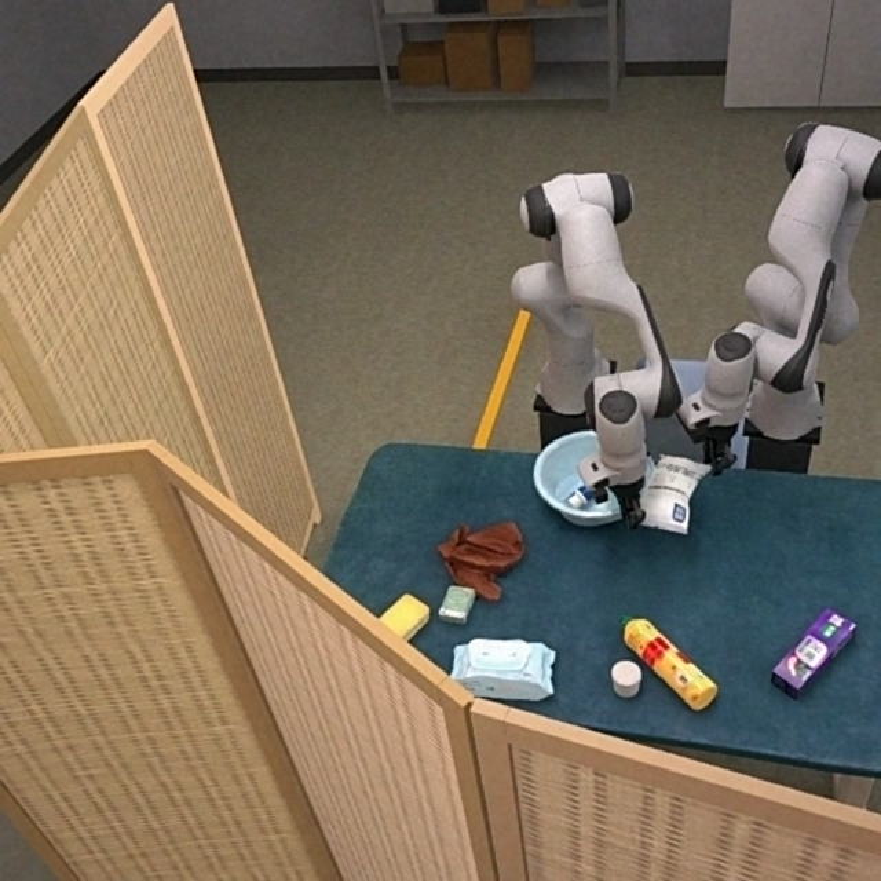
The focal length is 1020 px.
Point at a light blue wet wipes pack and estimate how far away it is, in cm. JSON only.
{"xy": [499, 672], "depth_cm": 191.8}
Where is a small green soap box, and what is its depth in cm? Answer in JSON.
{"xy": [464, 599], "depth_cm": 210.1}
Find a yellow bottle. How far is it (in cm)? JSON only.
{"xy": [669, 664], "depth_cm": 189.5}
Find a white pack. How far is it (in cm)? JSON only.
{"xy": [680, 478], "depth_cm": 211.1}
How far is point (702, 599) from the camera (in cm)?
206.1
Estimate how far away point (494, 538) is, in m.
2.200
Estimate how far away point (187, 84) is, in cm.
237.0
